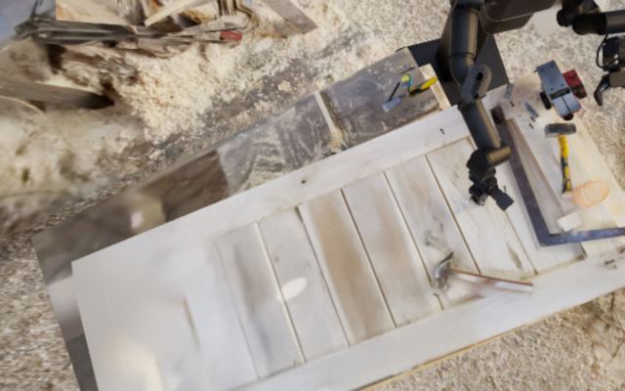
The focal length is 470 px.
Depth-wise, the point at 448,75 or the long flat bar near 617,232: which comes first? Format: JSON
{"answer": "long flat bar near 617,232"}

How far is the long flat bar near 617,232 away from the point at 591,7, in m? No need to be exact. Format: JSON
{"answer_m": 0.9}

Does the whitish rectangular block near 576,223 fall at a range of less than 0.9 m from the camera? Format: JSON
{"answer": false}

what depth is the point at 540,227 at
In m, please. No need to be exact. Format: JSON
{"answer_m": 1.8}

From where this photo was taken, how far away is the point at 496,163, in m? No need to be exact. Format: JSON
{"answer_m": 1.5}

